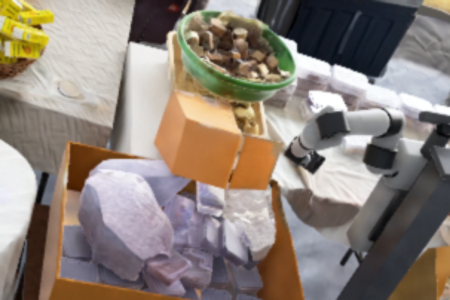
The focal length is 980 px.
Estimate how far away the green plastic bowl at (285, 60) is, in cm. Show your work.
True span ≈ 41.3 cm
Opposite edges: (176, 37), (295, 77)
Span in the image = √((295 − 176)² + (77 − 37)²) = 126 px
Distance = focal length × true span ÷ span in the image = 980 × 41.3 ÷ 126 = 321.2 cm
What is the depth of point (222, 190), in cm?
313.9
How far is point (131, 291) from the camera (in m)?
2.673
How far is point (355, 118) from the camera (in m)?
2.788
